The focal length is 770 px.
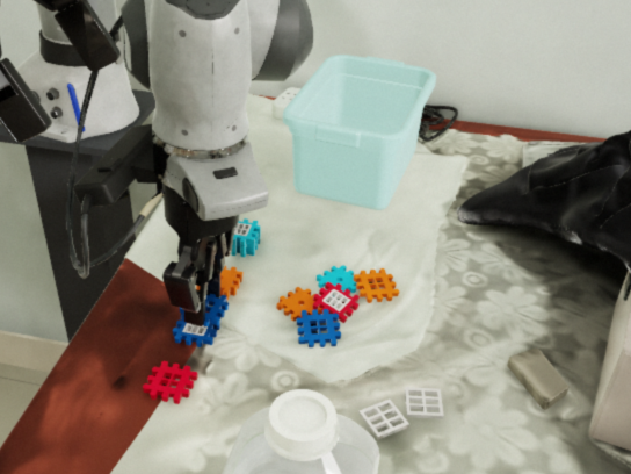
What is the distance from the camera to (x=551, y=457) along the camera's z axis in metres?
0.738

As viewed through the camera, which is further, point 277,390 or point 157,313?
point 157,313

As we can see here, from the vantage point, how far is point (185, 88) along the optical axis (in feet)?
2.085

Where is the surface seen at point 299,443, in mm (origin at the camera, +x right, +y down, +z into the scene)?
(-10, 130, 480)

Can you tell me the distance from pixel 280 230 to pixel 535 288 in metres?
0.332

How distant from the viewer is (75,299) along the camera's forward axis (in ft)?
4.582

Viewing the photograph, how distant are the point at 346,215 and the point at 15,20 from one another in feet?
2.432

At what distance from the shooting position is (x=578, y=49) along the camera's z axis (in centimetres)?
119.5

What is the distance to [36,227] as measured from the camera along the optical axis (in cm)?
164.2

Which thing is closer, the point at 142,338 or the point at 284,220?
the point at 142,338

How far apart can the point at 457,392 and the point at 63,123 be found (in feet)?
2.383

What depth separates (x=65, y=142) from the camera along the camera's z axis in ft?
3.770

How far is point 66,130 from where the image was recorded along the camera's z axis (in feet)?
3.813

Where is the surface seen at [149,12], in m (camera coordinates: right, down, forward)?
(-0.145, -0.194, 0.671)

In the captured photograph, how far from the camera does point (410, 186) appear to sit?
1119mm

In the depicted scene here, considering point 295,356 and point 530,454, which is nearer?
point 530,454

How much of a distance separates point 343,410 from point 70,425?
0.272 meters
